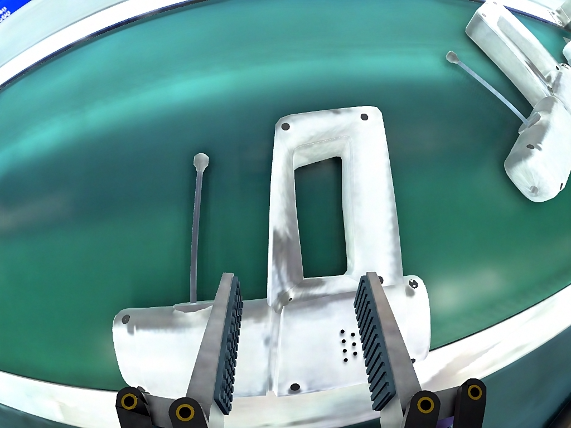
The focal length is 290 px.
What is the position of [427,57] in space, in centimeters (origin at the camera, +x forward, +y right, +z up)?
(25.6, 15.6, 17.1)

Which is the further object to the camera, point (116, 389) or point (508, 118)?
point (508, 118)

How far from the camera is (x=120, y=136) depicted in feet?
0.787

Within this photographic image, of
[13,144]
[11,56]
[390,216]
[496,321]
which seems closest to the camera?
[390,216]

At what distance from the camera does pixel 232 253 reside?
0.729 feet

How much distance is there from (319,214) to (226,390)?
159 mm

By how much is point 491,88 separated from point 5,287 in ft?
1.916

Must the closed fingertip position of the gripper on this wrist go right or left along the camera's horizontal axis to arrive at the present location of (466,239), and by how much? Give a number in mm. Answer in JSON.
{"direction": "right", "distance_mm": 156}

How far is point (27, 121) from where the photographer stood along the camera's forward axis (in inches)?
9.71

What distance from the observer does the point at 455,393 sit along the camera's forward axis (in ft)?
0.249

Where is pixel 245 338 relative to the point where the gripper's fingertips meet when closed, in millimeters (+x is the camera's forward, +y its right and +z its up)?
(24, -31, -40)

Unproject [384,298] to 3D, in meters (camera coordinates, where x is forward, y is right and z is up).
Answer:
(0.116, 0.043, -0.037)

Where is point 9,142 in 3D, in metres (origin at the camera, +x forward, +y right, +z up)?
(0.243, -0.358, 0.093)

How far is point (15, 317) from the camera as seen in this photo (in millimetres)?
208

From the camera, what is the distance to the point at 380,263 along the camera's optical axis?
0.588 ft

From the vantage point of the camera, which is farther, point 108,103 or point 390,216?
point 108,103

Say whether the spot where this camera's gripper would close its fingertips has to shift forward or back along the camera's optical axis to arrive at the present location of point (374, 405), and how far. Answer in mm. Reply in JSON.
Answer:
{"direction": "back", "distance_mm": 46}

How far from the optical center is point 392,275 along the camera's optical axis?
17.8 centimetres

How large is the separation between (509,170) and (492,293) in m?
0.120

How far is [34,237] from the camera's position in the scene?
0.223 meters

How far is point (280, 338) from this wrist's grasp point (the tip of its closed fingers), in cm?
4.7

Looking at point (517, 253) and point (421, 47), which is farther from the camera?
point (421, 47)

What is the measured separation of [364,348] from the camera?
0.117m

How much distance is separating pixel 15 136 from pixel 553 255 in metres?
0.660

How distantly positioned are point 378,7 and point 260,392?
39.6 centimetres

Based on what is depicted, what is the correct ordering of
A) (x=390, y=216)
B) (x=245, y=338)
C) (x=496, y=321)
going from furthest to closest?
(x=496, y=321) > (x=390, y=216) > (x=245, y=338)

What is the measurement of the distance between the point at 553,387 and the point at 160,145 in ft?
1.683
